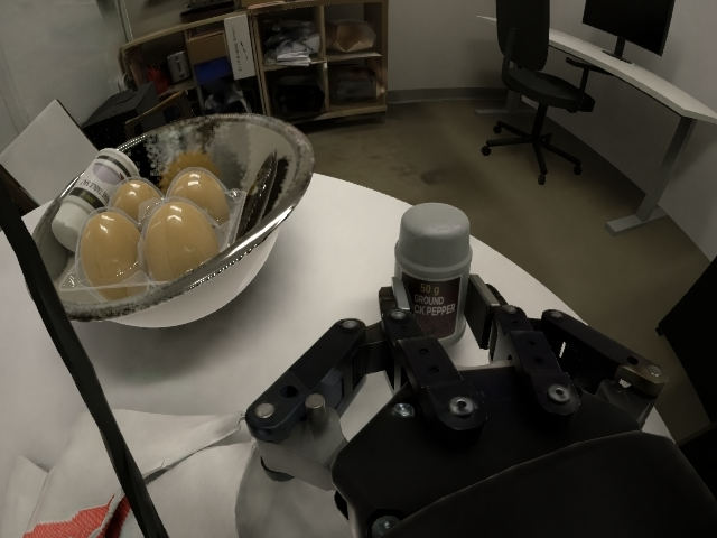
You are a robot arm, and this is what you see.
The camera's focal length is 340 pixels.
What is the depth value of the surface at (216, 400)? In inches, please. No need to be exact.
7in

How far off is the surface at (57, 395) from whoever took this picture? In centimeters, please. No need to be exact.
16cm

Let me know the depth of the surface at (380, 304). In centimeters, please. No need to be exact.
15cm

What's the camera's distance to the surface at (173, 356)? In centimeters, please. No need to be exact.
18cm

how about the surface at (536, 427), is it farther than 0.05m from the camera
yes

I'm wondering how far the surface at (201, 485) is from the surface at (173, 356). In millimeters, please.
104mm

